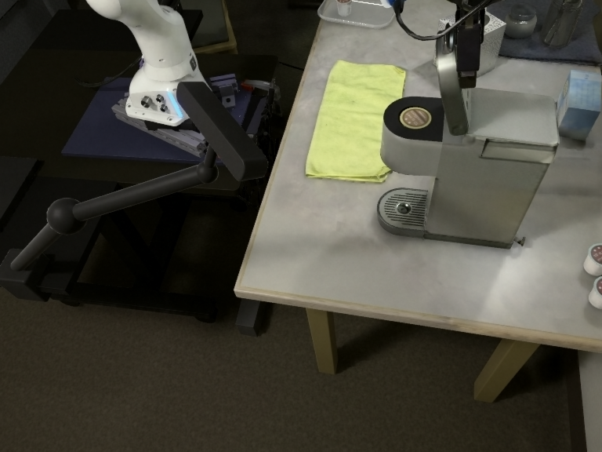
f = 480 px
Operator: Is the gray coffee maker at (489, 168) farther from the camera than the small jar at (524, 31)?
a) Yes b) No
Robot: b
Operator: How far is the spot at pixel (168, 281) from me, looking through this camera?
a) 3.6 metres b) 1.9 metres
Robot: b
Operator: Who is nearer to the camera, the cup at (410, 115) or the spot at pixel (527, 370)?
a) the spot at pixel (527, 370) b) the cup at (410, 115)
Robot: b
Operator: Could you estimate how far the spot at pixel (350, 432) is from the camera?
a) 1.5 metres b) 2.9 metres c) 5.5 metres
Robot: a
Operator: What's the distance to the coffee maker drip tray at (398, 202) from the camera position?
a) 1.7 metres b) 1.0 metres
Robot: b
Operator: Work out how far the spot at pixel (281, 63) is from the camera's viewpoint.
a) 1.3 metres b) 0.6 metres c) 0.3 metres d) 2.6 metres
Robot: d
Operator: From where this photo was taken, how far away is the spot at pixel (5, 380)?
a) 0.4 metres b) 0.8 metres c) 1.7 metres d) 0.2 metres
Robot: c
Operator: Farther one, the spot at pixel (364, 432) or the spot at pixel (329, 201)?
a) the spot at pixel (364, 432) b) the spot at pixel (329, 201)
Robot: a
